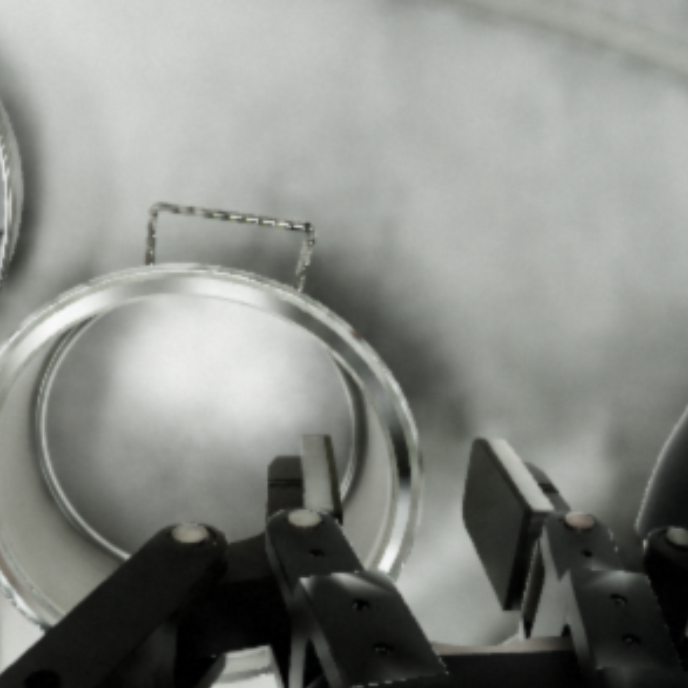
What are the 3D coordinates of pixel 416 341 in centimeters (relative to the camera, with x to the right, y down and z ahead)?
(1.8, -0.1, 19.1)

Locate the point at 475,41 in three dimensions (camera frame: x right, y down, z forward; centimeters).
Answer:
(3.2, -7.1, 17.2)

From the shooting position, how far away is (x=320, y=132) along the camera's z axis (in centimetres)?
17.5

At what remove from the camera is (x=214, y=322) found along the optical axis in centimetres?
18.3

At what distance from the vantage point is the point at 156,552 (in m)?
0.110

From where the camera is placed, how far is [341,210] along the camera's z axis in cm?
18.0

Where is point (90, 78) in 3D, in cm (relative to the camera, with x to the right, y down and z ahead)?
(-5.7, -6.2, 16.5)

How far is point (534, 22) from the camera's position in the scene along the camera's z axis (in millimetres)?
168

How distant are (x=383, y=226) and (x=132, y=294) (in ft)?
0.214

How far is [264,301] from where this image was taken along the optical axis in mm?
148

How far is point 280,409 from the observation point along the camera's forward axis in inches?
7.51

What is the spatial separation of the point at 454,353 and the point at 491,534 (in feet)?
0.178

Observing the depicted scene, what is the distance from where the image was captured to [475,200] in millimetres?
183

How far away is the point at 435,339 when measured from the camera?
0.629 ft
